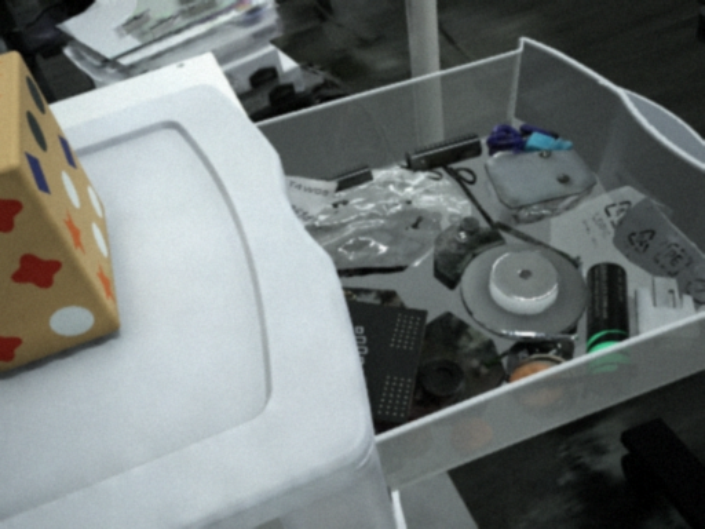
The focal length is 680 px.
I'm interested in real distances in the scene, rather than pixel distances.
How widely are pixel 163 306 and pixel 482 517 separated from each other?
1.089 meters

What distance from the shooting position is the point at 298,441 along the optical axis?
153 millimetres

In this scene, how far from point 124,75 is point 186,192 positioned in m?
0.897

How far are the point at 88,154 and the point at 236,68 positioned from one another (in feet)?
2.904

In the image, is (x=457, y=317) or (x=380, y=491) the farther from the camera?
(x=457, y=317)

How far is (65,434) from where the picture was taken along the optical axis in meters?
0.167

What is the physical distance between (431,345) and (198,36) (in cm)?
96.1

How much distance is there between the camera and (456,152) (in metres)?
0.305

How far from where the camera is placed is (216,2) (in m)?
1.106

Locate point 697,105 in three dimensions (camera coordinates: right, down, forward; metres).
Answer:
(0.937, -0.432, 1.847)

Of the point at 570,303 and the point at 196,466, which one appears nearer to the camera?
the point at 196,466

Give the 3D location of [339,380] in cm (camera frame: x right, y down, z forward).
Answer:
(-0.3, 2.8, 16.2)

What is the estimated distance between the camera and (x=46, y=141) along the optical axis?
177 mm

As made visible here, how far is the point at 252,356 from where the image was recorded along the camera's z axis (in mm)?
175

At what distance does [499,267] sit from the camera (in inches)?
9.84

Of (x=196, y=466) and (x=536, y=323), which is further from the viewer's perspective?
(x=536, y=323)

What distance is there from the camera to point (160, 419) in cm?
16.5
